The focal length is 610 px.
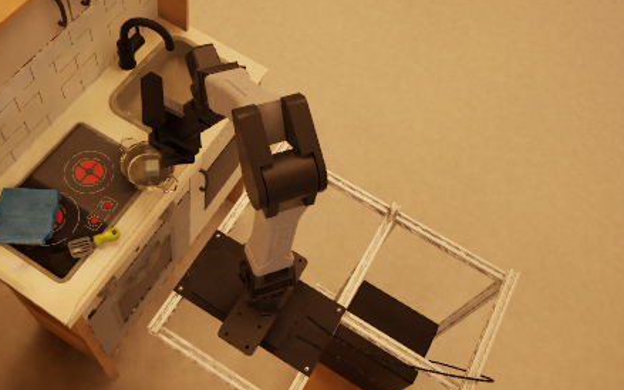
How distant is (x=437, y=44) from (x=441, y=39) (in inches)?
1.46

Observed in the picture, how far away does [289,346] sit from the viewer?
1.059 metres

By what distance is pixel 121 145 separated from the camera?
116.5cm

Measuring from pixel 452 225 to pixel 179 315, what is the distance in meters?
0.907

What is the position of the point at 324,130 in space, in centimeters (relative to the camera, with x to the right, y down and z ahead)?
(4.3, -22.2, 208.7)

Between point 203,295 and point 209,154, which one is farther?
point 209,154

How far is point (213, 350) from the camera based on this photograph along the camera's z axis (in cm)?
169.6

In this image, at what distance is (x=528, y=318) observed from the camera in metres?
1.906

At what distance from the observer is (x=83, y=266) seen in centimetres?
105.2

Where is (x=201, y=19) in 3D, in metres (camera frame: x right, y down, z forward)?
(-0.412, -0.652, 2.216)

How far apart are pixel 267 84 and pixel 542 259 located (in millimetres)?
1077

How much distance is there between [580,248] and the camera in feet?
6.722

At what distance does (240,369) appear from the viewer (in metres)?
1.688

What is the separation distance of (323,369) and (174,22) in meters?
0.961

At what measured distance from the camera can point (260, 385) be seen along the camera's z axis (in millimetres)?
1679

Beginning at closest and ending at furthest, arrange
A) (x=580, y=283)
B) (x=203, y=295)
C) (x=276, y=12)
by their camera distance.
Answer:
(x=203, y=295) → (x=580, y=283) → (x=276, y=12)

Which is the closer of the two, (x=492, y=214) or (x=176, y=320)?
(x=176, y=320)
